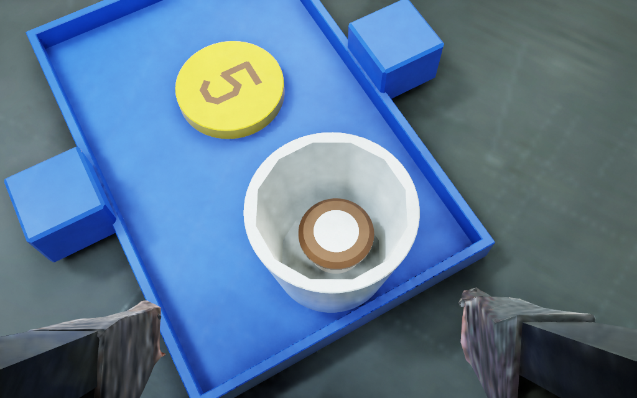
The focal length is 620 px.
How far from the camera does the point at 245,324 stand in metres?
0.19

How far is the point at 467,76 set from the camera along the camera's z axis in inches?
9.06

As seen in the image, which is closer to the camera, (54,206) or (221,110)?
(54,206)

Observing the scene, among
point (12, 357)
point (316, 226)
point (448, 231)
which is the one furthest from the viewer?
point (448, 231)

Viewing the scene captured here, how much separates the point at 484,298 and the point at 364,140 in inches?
2.52

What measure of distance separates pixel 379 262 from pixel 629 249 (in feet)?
0.27

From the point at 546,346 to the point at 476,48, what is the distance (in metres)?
0.16

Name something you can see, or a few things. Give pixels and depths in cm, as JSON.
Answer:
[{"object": "coin", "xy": [225, 71], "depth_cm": 22.0}, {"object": "small brown container", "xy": [326, 239], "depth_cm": 17.8}]

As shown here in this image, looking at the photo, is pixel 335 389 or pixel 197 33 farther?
pixel 197 33

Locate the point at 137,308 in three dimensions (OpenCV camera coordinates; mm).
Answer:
(-37, 23, 129)

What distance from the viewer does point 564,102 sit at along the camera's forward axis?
0.738 feet

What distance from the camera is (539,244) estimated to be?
0.20 metres

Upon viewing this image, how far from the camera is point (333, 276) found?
0.623 feet

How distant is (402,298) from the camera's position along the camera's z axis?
187mm

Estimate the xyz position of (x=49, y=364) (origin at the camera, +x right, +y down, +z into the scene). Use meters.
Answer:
(-0.038, 0.023, 0.088)

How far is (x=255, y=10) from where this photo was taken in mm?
240

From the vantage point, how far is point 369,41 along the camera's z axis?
0.679 ft

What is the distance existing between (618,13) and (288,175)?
15.5cm
